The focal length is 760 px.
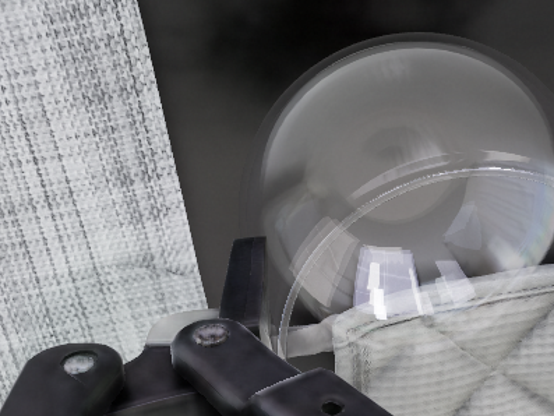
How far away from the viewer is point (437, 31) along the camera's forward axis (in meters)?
0.252

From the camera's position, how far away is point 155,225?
0.275 m

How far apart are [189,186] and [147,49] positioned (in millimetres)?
49

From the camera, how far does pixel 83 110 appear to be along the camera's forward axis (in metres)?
0.258

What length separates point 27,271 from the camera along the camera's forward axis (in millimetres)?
282

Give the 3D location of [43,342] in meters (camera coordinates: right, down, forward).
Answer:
(-0.088, 0.051, 0.293)

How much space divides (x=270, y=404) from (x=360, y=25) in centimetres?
18.2

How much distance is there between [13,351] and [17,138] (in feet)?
0.279

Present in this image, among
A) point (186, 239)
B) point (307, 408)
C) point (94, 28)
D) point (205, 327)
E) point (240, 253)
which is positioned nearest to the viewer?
point (307, 408)

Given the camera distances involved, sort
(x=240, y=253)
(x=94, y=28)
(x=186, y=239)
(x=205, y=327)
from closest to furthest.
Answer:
(x=205, y=327)
(x=240, y=253)
(x=94, y=28)
(x=186, y=239)

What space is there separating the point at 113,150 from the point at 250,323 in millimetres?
154

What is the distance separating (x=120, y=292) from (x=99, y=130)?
0.062 metres

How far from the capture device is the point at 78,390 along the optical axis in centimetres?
10.4

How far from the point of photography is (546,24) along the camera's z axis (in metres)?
0.251

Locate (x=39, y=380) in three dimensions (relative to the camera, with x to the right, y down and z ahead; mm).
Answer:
(-32, 24, 106)

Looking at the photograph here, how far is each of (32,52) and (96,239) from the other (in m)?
0.068

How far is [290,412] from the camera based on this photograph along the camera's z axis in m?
0.090

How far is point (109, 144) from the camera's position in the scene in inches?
10.35

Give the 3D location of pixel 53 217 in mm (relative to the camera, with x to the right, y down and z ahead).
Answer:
(-78, 3, 273)

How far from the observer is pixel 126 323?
0.290 m

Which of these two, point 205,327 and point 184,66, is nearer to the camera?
point 205,327

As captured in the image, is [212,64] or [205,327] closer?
[205,327]
